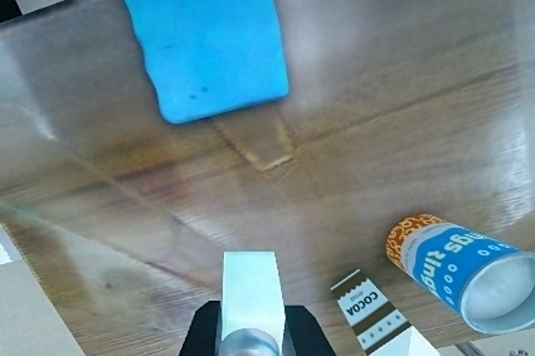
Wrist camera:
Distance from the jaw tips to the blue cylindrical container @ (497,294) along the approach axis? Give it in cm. 3.4
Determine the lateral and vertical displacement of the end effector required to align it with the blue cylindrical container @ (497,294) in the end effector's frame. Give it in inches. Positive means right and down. +7.2, +1.3
